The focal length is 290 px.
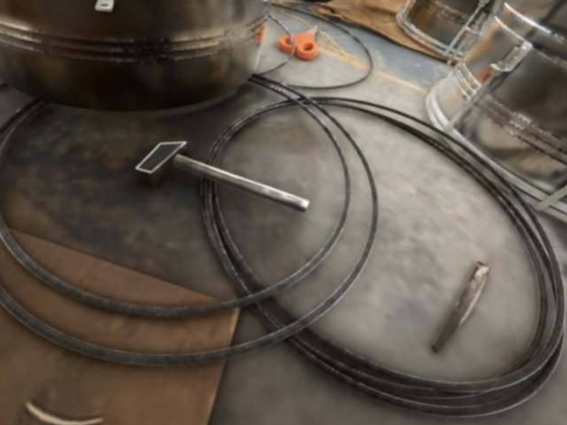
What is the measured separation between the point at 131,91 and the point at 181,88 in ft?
0.21

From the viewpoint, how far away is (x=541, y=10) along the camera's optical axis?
40.9 centimetres

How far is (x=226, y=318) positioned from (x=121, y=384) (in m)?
0.09

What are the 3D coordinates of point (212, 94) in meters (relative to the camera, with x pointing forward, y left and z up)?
(0.388, 0.115, 0.175)

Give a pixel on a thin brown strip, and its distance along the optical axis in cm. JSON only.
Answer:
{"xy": [474, 282], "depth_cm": 35.8}

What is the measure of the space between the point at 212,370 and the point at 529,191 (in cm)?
47.7

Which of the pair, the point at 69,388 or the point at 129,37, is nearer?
the point at 69,388

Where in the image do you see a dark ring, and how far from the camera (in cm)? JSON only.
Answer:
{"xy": [482, 385], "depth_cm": 28.2}

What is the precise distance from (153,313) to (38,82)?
1.049 ft

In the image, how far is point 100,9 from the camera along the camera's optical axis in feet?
0.71

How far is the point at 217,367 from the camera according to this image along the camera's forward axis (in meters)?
0.22

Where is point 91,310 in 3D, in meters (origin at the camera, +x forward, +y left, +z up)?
(0.205, 0.156, -0.075)

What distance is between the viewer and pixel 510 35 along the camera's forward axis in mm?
444

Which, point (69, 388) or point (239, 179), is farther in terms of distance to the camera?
point (239, 179)

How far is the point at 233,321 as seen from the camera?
23.9 centimetres

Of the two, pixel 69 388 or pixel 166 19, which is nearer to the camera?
pixel 69 388

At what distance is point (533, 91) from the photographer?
1.400 feet

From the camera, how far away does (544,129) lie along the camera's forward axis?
0.43 meters

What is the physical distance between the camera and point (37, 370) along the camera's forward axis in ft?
0.57

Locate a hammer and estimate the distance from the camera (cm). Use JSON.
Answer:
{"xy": [162, 162], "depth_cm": 29.5}
